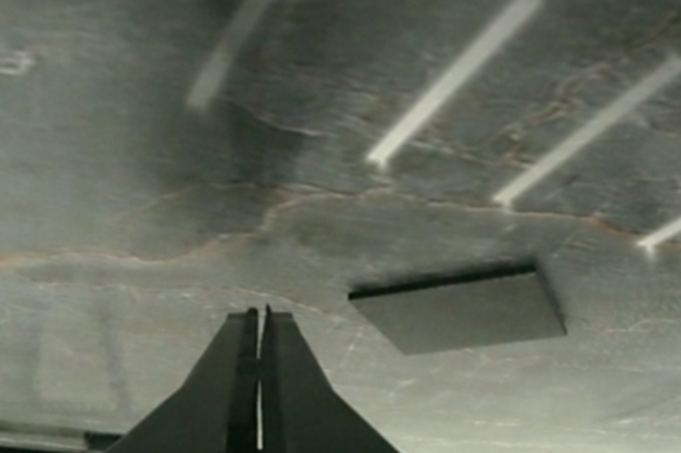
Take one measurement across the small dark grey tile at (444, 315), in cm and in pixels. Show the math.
Real span ≈ 3.6 cm
Endpoints: (374, 327), (552, 299)
Span in the image = √((552 − 374)² + (327 − 299)²) = 180 px
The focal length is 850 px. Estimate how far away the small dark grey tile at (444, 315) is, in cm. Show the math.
Depth = focal length × real span / span in the image = 850 × 3.6 / 180 = 17.0 cm
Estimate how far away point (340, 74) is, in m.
0.108
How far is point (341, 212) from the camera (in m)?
0.140
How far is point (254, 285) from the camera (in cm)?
16.7
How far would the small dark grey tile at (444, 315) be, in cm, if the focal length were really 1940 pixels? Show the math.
Depth = focal length × real span / span in the image = 1940 × 3.6 / 180 = 38.8 cm
